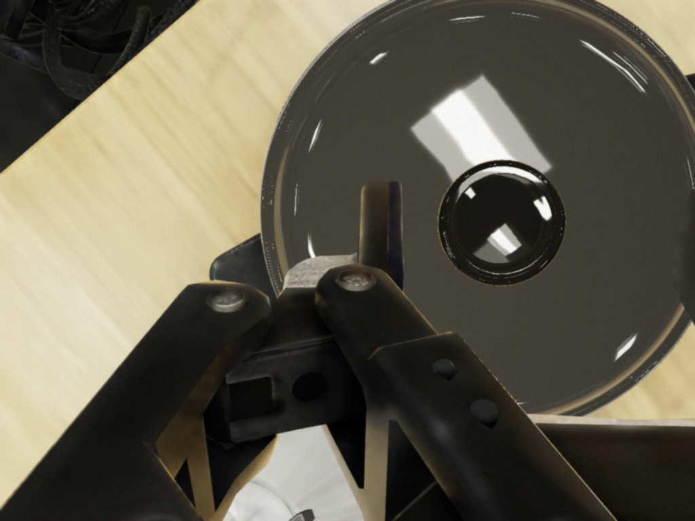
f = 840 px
Q: where's the spot at (93, 291) from the tool tip, lateral vertical and depth
A: Move the gripper 132 mm left, 77 mm down and 95 mm forward.
Q: where's the spot at (138, 264) from the tool tip, lateral vertical and depth
A: Move the gripper 115 mm left, 68 mm down and 98 mm forward.
Q: I need the distance from the fingertips to the spot at (210, 188).
A: The spot at (210, 188) is 147 mm away.
